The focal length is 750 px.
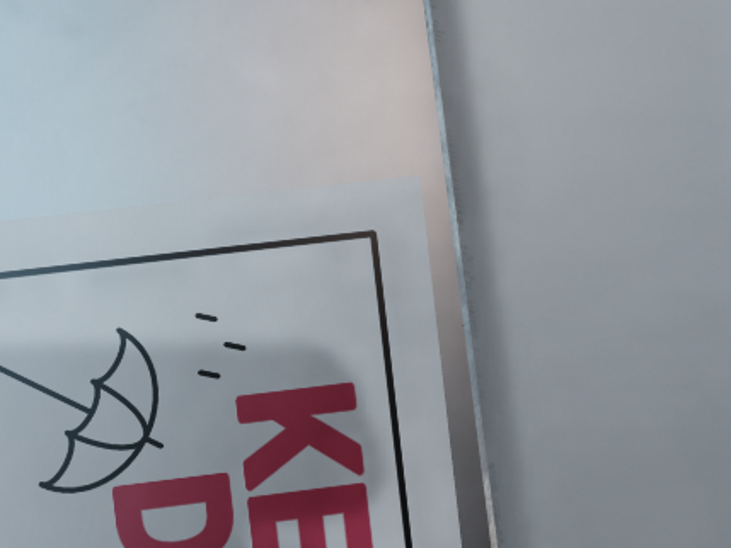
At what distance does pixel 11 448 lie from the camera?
0.336 feet

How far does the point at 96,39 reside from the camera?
0.103m

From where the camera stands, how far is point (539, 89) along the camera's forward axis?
131 millimetres

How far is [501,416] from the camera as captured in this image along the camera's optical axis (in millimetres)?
131

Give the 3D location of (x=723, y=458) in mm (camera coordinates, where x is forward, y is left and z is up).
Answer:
(135, -62, -32)

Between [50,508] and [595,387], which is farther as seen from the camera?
[595,387]

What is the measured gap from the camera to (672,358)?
0.440ft

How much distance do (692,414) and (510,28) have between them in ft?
0.244

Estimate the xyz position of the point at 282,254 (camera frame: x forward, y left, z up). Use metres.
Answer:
(0.105, 0.012, 0.003)

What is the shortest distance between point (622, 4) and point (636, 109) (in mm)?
18

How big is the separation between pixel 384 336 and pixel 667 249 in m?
0.058

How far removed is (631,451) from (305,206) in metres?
0.073

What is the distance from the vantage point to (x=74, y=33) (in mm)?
102

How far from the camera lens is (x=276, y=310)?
0.106m

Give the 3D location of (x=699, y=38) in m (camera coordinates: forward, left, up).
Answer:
(0.133, -0.058, 0.041)

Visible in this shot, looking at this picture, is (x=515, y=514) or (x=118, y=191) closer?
(x=118, y=191)

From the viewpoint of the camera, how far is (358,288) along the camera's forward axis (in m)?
0.107

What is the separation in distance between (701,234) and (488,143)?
0.041 metres

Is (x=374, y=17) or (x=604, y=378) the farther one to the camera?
(x=604, y=378)

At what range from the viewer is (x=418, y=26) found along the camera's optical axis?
4.22 inches

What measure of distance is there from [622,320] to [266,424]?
2.60 inches
